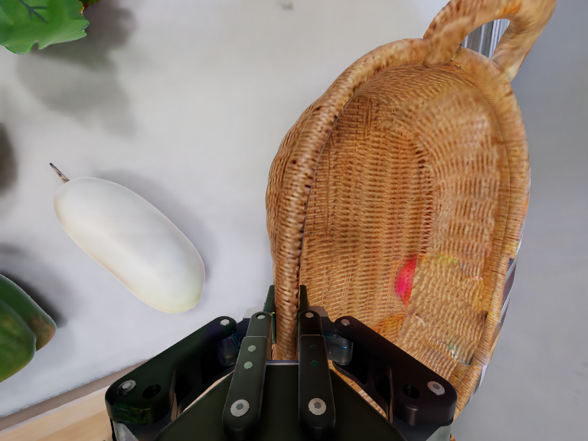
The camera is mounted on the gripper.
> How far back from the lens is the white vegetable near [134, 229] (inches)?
The camera is 7.0 inches from the white vegetable near [134, 229].
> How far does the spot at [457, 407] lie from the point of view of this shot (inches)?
The spot at [457, 407] sits about 10.4 inches away.
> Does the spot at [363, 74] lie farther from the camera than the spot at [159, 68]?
nope
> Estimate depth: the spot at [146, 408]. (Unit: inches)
It's 3.3 inches away.
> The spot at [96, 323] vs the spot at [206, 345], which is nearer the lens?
The spot at [206, 345] is closest.
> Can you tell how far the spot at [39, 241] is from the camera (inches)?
Depth: 7.9 inches.
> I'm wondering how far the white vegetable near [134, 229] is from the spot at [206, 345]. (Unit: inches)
Straight line: 4.3 inches.
